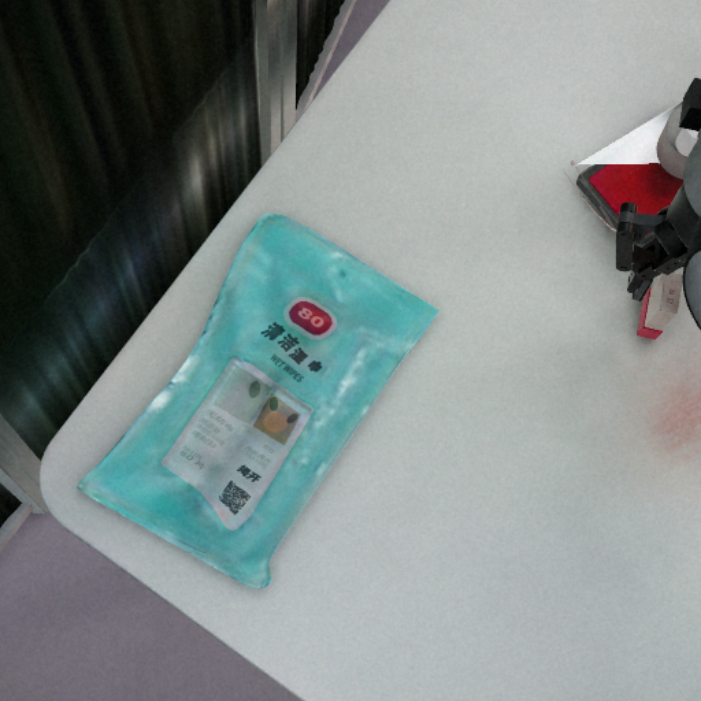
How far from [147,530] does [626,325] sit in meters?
0.425

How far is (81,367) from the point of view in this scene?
1.561 m

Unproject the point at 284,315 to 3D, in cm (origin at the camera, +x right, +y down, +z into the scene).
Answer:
(-5.3, -2.8, 106.0)

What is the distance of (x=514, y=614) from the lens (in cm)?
102.7

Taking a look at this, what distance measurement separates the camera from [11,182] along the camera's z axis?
109.5 centimetres

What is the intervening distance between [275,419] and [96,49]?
346mm

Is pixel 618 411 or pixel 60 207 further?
pixel 60 207

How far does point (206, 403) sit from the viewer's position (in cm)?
103.8

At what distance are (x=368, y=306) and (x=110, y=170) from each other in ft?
1.154

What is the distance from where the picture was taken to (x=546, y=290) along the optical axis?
110.4 centimetres

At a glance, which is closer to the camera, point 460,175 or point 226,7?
point 460,175

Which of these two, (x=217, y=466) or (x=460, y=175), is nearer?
(x=217, y=466)

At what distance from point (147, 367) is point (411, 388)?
21.5 cm

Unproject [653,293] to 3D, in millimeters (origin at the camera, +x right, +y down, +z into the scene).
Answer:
(243, -45, 1070)

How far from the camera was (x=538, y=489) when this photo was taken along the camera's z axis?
1056 mm

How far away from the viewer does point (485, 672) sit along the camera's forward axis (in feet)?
3.324

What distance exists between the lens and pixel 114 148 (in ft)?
4.133
